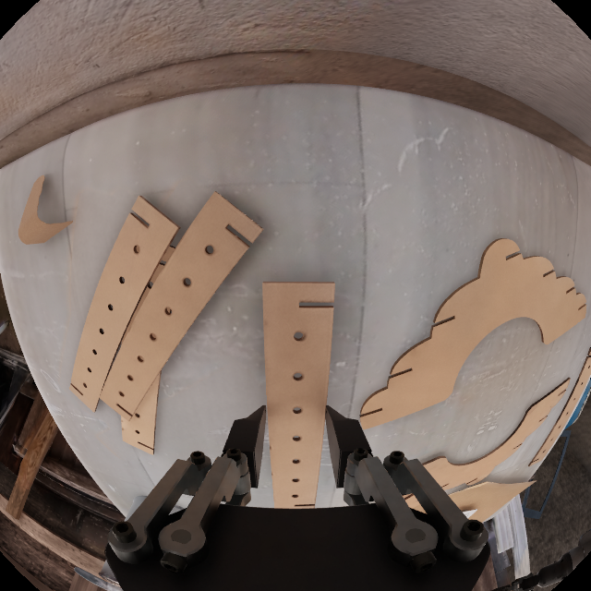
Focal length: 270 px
Question: Would you say the spot at 186,75 is behind the brown holed strip at 288,394, depth-wise, from the camera's view?
Answer: yes

Question: what is distance of the brown torn paper scrap at 30,221 to the camera
Use a full sentence.
Answer: The estimated depth of the brown torn paper scrap at 30,221 from the camera is 114 mm.

Question: What's the distance between the brown holed strip at 288,394 and the brown torn paper scrap at 30,221? Use a full sentence.
Answer: Going straight from the brown holed strip at 288,394 to the brown torn paper scrap at 30,221 covers 208 mm.

